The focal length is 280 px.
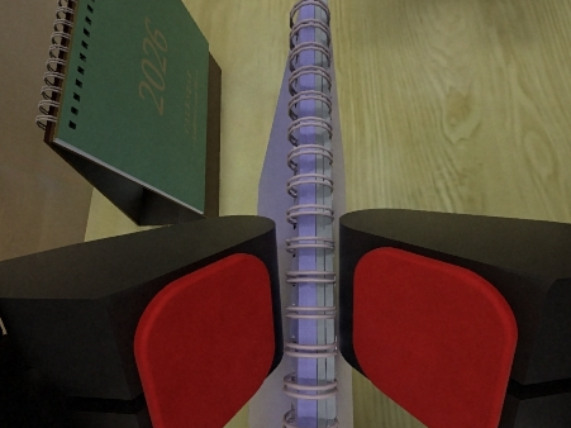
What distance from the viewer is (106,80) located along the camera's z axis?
7.02 inches

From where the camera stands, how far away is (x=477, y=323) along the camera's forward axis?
41mm

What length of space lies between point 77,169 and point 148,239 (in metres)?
0.148

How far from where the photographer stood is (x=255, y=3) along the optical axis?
0.386 m

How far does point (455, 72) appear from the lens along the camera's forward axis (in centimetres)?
34.4

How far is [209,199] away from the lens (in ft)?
0.934

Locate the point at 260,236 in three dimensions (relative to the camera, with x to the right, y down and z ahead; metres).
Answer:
(-0.005, 0.005, 0.062)

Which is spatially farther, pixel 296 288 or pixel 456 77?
pixel 456 77

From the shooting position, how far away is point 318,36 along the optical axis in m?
0.098

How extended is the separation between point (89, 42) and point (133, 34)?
4.6 centimetres

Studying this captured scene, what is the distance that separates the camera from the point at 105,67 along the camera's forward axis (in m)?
0.179

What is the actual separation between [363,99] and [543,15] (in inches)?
10.25

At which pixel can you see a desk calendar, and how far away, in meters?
(152, 138), 0.210 meters

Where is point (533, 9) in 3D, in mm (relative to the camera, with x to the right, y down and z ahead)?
(314, -255, 368)

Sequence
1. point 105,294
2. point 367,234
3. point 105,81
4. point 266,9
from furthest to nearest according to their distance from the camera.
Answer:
1. point 266,9
2. point 105,81
3. point 367,234
4. point 105,294

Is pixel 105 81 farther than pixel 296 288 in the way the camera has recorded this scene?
Yes

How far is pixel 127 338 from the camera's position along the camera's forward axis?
0.040 metres

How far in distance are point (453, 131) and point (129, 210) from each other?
0.352 m
